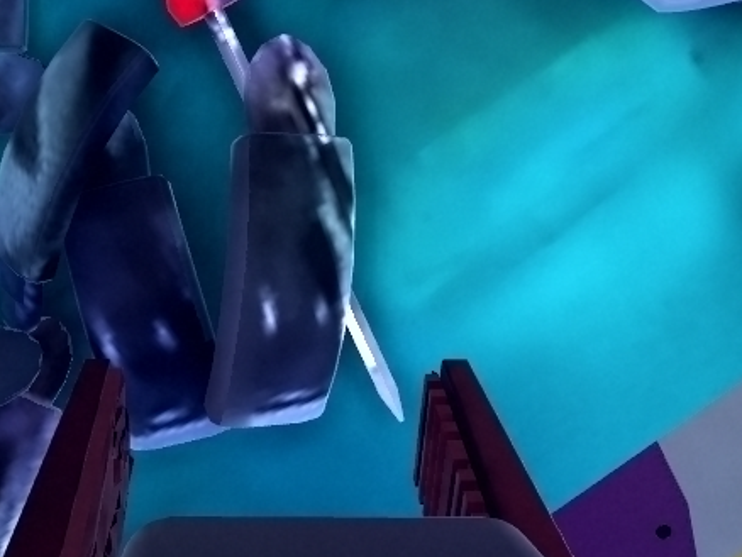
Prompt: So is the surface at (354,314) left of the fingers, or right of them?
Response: right

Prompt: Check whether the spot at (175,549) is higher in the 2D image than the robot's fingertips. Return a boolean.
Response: False.

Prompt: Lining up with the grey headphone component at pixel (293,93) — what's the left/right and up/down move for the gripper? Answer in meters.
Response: 0.006 m to the right and 0.032 m up to line up with the grey headphone component at pixel (293,93).

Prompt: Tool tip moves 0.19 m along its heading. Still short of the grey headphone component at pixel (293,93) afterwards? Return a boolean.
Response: false

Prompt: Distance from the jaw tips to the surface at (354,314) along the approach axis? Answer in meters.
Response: Estimated 0.068 m.

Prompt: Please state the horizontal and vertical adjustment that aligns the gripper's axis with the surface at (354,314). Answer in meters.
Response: To line the gripper up with the surface at (354,314) in its own frame, it should move 0.021 m to the right and 0.019 m down.

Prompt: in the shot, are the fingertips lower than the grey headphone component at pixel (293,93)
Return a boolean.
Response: True.

